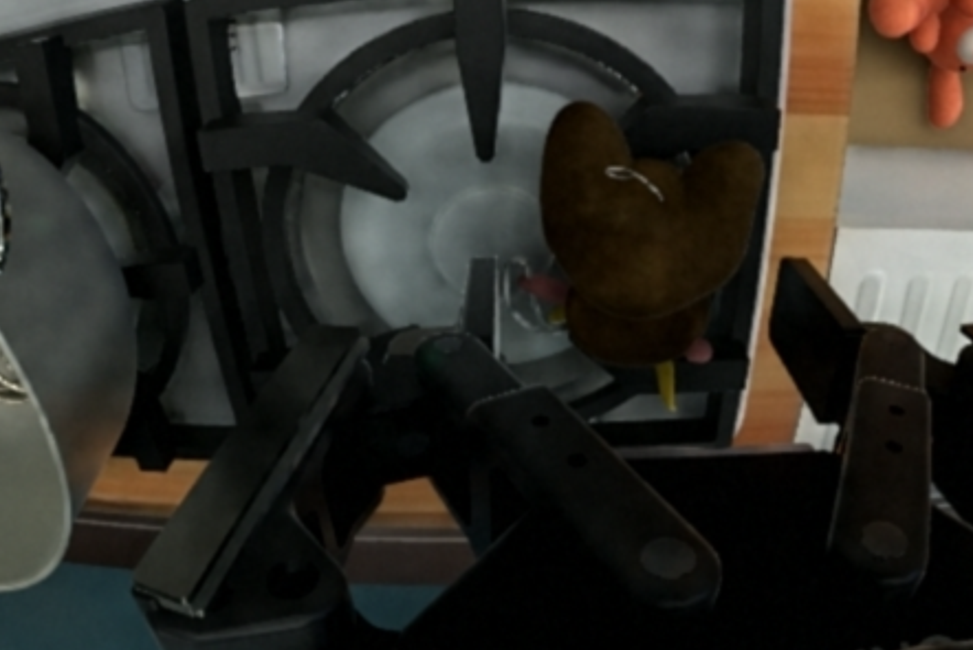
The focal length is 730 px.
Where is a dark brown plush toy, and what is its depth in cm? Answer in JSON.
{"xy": [670, 252], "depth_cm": 13.2}
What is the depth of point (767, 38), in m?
0.147
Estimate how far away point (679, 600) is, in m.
0.066
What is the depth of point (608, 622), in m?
0.071
